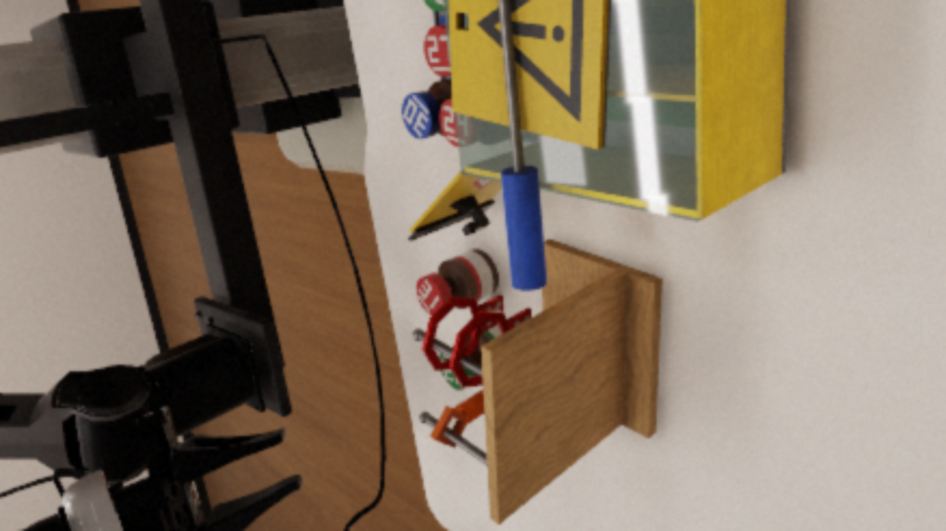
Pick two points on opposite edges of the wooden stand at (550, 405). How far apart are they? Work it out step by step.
Actual span ≈ 16.5 cm
Opposite edges: (488, 491), (647, 273)
Apparent span = √((647 - 488)² + (491 - 273)²) = 270 px
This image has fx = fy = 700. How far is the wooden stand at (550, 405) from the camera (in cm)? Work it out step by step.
Depth = focal length × actual span / apparent span = 700 × 16.5 / 270 = 42.8 cm
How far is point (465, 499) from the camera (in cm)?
69.9
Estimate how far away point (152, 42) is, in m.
0.75
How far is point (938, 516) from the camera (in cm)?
36.0
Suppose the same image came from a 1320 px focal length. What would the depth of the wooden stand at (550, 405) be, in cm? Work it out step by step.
Depth = focal length × actual span / apparent span = 1320 × 16.5 / 270 = 80.7 cm
